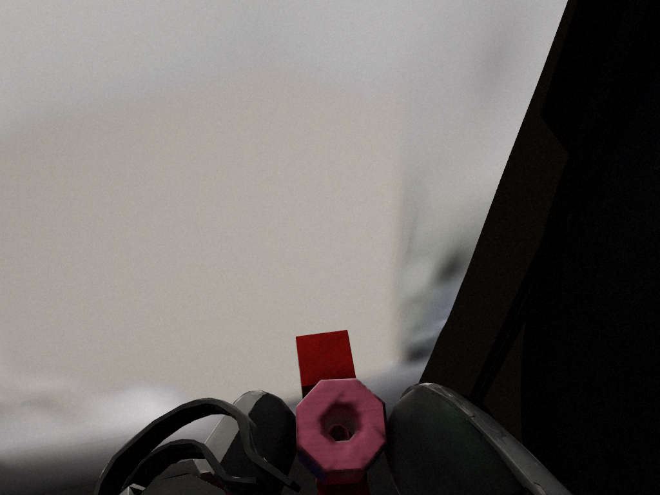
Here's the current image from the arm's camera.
What's the z-distance of the poise at (371,435) from the camera, in centimeters? A rough figure will do. Digits only.
13

Looking at this photo, what's the depth of the point at (145,436), in centimeters? A rough figure will do. Digits only.
8

Camera-to-point at (271,420) range, in centimeters? A rough figure will do. Digits only.
14

How long would a straight line from the point at (407,417) to the point at (320,425) be, in centimeters? A rough figure will do. Digits only.
2

The point at (314,336) vs the point at (407,417): how much deeper into the scene is the first, in centimeters? A rough figure will do. Digits only.
4

how far between the poise at (371,435) and the point at (145,436)
Answer in centimeters. A rough figure will do. Digits only.
7

What is the depth value of the point at (320,425), in centimeters? A rough figure will do. Digits only.
13

What is the depth value of the point at (427,434), in centimeters? A rough figure will do. Digits only.
13

